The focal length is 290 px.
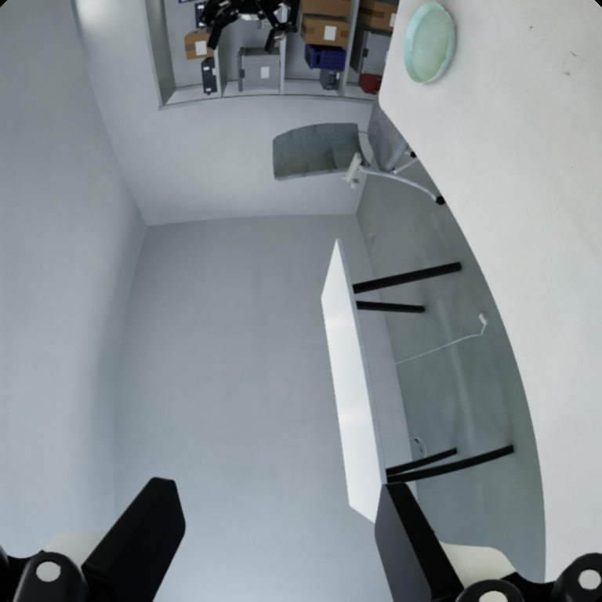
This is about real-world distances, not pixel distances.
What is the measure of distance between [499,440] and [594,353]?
1.290 m

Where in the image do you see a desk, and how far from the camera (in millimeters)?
(369,462), 998 millimeters

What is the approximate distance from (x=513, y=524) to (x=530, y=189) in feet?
5.070

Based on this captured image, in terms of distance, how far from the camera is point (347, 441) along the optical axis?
1.341 m

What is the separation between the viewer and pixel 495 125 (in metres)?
0.297

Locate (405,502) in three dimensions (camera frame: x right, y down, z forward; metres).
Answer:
(0.024, 0.046, 0.052)

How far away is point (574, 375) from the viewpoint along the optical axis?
8.46 inches

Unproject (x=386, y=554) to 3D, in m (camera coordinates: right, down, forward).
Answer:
(0.021, 0.063, 0.050)

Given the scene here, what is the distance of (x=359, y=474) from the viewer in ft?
3.706

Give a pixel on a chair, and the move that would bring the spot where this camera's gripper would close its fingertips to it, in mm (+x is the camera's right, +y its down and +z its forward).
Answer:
(336,149), offset (203, -893, 1375)

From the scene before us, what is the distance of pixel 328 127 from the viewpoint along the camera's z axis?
1.451 metres

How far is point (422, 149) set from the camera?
51.3cm

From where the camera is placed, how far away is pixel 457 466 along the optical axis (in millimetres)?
995

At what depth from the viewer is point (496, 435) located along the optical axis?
1.114m

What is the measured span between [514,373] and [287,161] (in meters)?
1.580

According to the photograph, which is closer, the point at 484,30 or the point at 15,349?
the point at 484,30

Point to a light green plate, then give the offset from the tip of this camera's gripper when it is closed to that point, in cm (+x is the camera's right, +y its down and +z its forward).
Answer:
[418, 48], offset (25.5, -58.9, 34.3)

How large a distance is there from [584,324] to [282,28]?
1.734 feet

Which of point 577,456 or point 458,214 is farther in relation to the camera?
point 458,214

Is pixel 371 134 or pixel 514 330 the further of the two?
pixel 371 134
